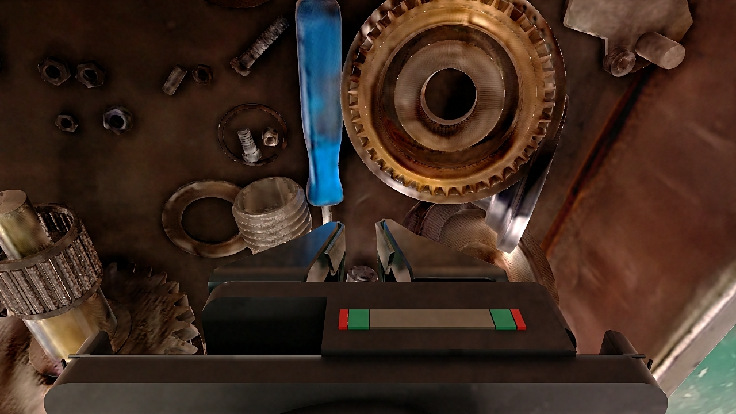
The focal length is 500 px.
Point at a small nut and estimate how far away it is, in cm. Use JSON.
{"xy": [111, 125], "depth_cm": 22.1}
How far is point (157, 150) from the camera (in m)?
0.238
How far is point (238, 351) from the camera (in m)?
0.104
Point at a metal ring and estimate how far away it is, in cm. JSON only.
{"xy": [173, 223], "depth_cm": 25.9}
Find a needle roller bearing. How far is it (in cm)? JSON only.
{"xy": [60, 259], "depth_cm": 18.4}
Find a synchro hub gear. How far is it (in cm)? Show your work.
Pixel: (508, 124)
Edge pixels: (341, 102), (565, 102)
Span in pixels = 565 − 341 = 224 px
True span ≈ 9.2 cm
Depth = focal length × true span / span in pixels = 500 × 9.2 / 224 = 20.5 cm
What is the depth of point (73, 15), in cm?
19.9
